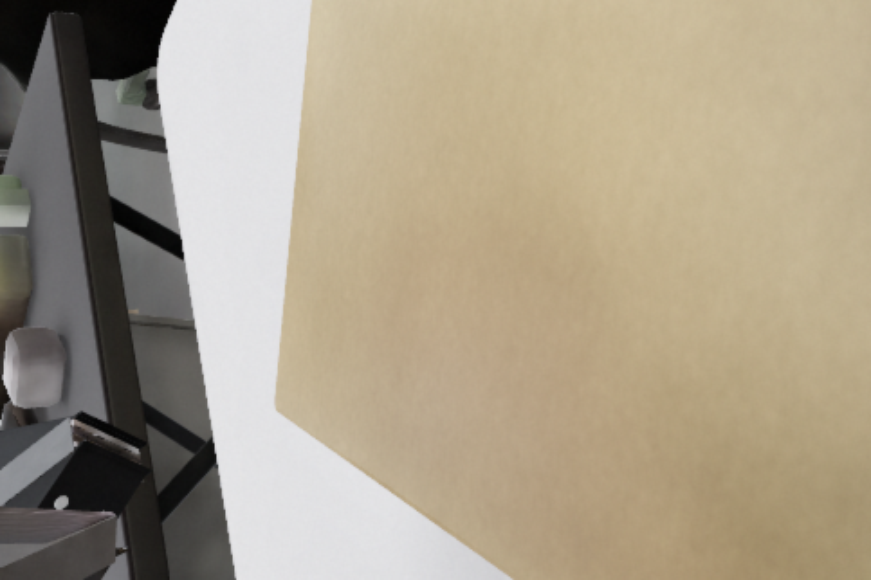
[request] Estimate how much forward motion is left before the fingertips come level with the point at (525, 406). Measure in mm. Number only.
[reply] 80
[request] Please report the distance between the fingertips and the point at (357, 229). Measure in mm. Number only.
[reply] 136
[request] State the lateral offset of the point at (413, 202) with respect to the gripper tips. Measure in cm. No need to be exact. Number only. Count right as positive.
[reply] 2
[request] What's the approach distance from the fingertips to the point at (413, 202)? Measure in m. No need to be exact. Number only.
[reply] 0.11
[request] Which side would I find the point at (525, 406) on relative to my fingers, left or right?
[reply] right
